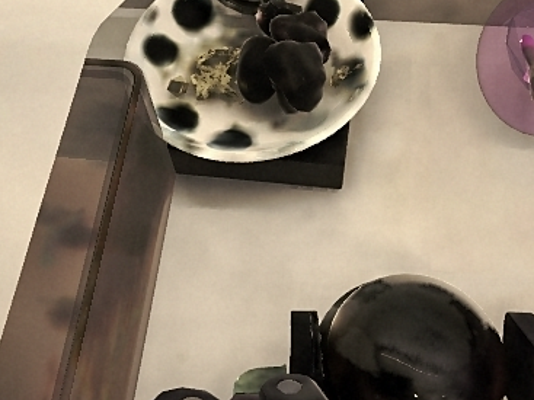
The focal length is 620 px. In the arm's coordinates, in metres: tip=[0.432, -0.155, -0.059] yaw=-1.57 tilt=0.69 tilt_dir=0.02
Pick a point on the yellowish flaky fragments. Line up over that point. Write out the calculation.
Yellowish flaky fragments: pixel (211, 83)
Spot straight below the gripper: (400, 348)
Error right in the image ≈ -0.063 m
Error up in the image ≈ 0.108 m
Image right, in the arm's axes = (cos(yaw), sin(yaw)) = (cos(-1.57), sin(-1.57)) = (0.001, -1.000)
Image up, in the arm's axes = (-sin(yaw), cos(yaw)) = (1.000, 0.001)
Move = error right × image right + error up × image up = -0.063 × (0.001, -1.000) + 0.108 × (1.000, 0.001) = (0.108, 0.063) m
New position = tip + move = (0.432, -0.155) + (0.108, 0.063) = (0.540, -0.092) m
Distance to move = √(0.108² + 0.063²) = 0.125 m
Lined up before moving (within 0.02 m)? 0.125 ≥ 0.02, so no
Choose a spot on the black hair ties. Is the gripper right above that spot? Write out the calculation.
Black hair ties: pixel (297, 32)
Spot straight below the gripper: (400, 348)
Error right in the image ≈ -0.029 m
Error up in the image ≈ 0.111 m
Image right, in the arm's axes = (cos(yaw), sin(yaw)) = (cos(-1.57), sin(-1.57)) = (0.001, -1.000)
Image up, in the arm's axes = (-sin(yaw), cos(yaw)) = (1.000, 0.001)
Move = error right × image right + error up × image up = -0.029 × (0.001, -1.000) + 0.111 × (1.000, 0.001) = (0.111, 0.029) m
New position = tip + move = (0.432, -0.155) + (0.111, 0.029) = (0.543, -0.126) m
Distance to move = √(0.111² + 0.029²) = 0.115 m
Lined up (within 0.02 m)? 0.115 ≥ 0.02, so no
